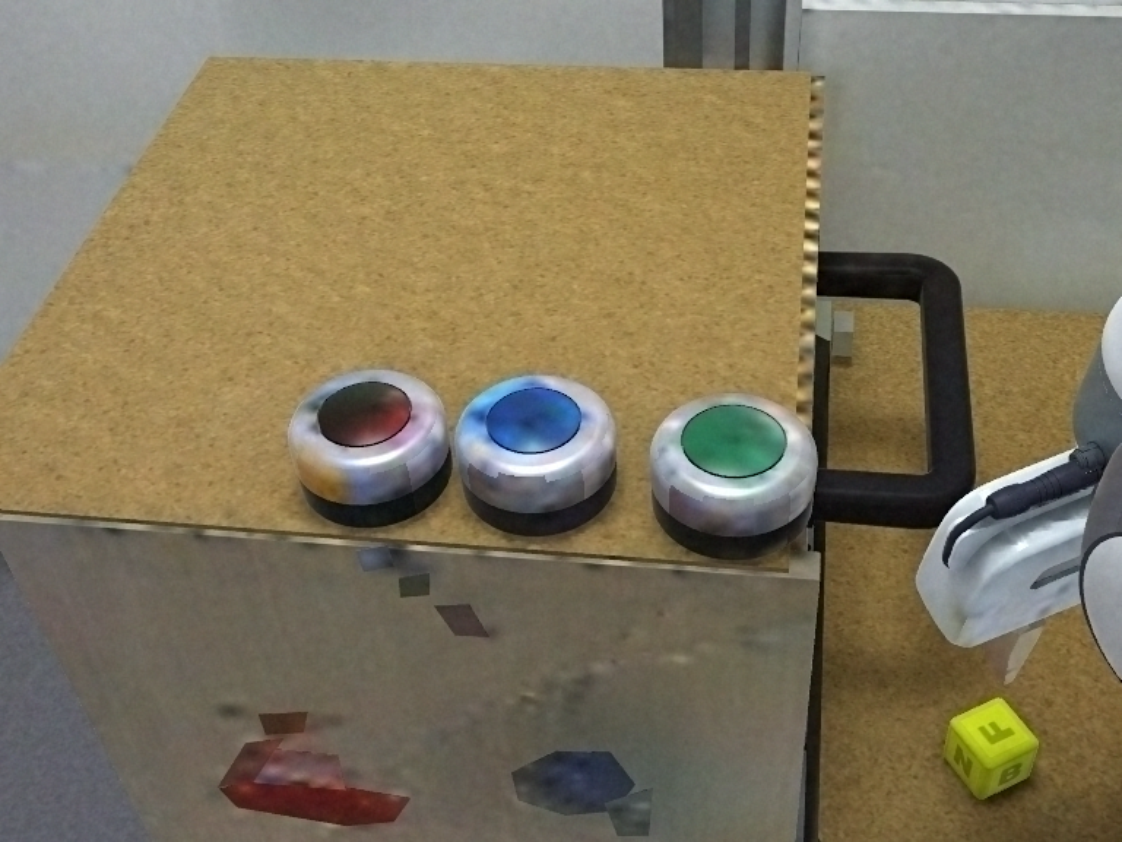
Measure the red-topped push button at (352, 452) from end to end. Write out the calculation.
Actual span ≈ 6.9 cm
Edges: (295, 467), (448, 429)
Span in pixels = sqrt((448 - 295)^2 + (467 - 429)^2) = 158 px
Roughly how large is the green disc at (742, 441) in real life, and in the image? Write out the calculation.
Actual span ≈ 4.3 cm
Edges: (682, 441), (784, 441)
Span in pixels = 784 - 682 = 102 px
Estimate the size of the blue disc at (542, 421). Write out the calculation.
Actual span ≈ 4.0 cm
Edges: (487, 421), (579, 421)
Span in pixels = 579 - 487 = 92 px
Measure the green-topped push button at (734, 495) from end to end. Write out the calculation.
Actual span ≈ 7.4 cm
Edges: (734, 393), (734, 559)
Span in pixels = 559 - 393 = 166 px
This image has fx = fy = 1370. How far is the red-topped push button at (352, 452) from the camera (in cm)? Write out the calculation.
Depth = focal length * actual span / span in pixels = 1370 * 6.9 / 158 = 59.8 cm
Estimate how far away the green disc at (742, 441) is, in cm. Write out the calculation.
Depth = focal length * actual span / span in pixels = 1370 * 4.3 / 102 = 57.8 cm
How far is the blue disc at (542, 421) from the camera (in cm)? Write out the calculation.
Depth = focal length * actual span / span in pixels = 1370 * 4.0 / 92 = 59.6 cm
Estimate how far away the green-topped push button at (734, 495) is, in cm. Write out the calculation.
Depth = focal length * actual span / span in pixels = 1370 * 7.4 / 166 = 61.1 cm
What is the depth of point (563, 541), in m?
0.596
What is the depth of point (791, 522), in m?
0.575
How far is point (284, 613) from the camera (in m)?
0.650
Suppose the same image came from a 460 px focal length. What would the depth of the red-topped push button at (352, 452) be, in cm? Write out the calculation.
Depth = focal length * actual span / span in pixels = 460 * 6.9 / 158 = 20.1 cm
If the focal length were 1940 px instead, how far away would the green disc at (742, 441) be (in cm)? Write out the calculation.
Depth = focal length * actual span / span in pixels = 1940 * 4.3 / 102 = 81.8 cm
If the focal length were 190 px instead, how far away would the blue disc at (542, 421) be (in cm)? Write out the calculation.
Depth = focal length * actual span / span in pixels = 190 * 4.0 / 92 = 8.3 cm
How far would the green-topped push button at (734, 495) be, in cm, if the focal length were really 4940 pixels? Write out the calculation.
Depth = focal length * actual span / span in pixels = 4940 * 7.4 / 166 = 220.2 cm
